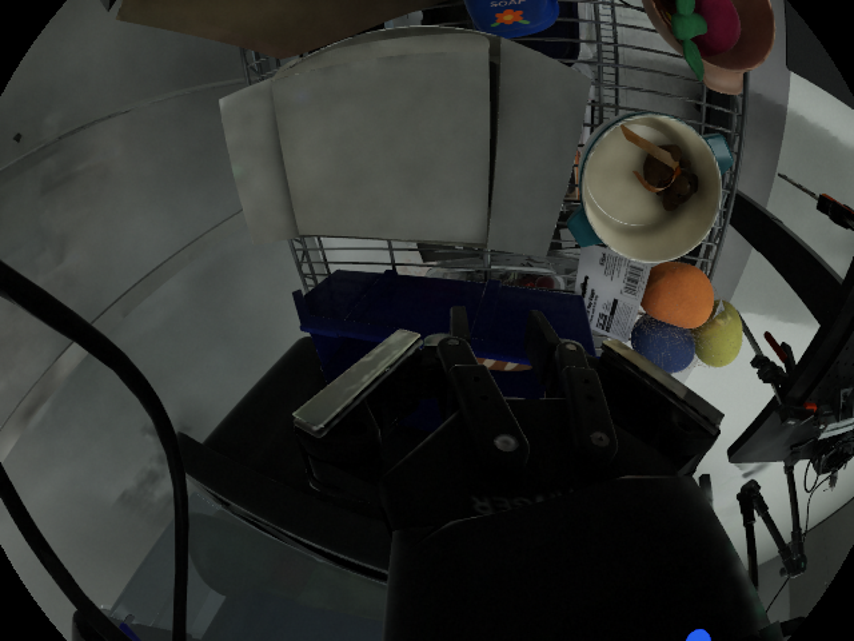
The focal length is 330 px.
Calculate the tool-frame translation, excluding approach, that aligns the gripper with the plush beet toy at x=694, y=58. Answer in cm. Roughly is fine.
Right by 15 cm, up by 19 cm
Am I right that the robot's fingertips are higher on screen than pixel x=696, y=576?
Yes
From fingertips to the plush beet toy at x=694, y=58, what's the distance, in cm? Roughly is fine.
About 24 cm
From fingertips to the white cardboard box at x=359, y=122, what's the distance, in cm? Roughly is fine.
About 14 cm
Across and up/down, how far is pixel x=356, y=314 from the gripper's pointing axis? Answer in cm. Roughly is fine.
Left by 11 cm, down by 6 cm
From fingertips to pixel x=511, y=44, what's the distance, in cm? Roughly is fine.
About 15 cm
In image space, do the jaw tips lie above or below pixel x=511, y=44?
Below
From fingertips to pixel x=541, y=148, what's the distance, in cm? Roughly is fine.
About 9 cm
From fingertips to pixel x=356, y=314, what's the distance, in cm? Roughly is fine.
About 18 cm
